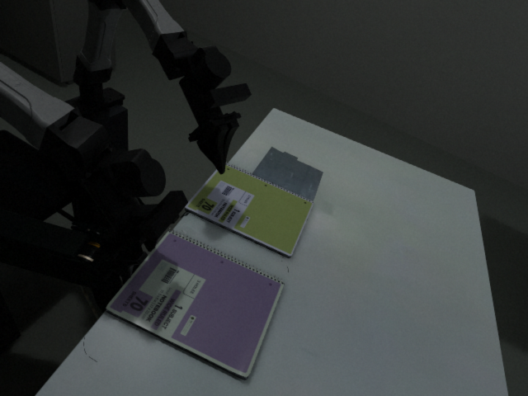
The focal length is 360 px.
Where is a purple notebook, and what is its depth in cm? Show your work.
Position in the image: (205, 294)
Edge pixels: (137, 268), (266, 331)
Span in pixels = √((266 - 137)² + (331 - 268)²) = 144 px
True span ≈ 26.1 cm
Depth = focal length · true span / span in pixels = 360 · 26.1 / 144 = 65.2 cm
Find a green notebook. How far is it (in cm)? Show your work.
Position in the image: (256, 213)
Edge pixels: (202, 185), (302, 230)
Span in pixels = √((302 - 202)² + (230 - 185)²) = 110 px
True span ≈ 26.0 cm
Depth = focal length · true span / span in pixels = 360 · 26.0 / 110 = 85.1 cm
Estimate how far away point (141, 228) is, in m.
0.532
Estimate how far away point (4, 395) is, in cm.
108.9
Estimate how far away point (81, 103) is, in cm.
105.5
